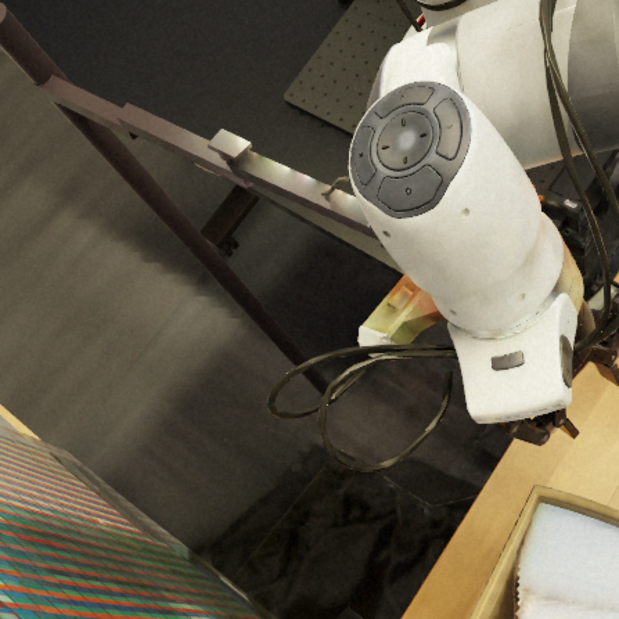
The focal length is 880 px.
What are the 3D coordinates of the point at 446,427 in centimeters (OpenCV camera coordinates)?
(32.7, 28.0, 205.7)

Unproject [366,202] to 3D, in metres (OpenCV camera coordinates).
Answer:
(0.031, -0.054, 0.477)

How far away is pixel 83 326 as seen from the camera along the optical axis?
249.6cm

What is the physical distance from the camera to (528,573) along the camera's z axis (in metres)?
0.761

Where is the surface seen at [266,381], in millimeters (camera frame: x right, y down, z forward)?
(-108, 188, 2254)

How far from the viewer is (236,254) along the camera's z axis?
7.990 ft

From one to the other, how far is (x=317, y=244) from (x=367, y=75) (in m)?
0.936

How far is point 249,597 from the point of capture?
194.0cm

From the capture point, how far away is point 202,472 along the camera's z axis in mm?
2207

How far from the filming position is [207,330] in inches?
93.27

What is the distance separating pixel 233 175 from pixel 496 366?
0.533 meters

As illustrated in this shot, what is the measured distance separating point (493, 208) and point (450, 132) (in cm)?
4.5

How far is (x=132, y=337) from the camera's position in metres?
2.433

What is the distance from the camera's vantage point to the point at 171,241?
8.258 feet

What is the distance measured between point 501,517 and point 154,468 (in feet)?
4.437

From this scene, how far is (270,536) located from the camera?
6.722ft
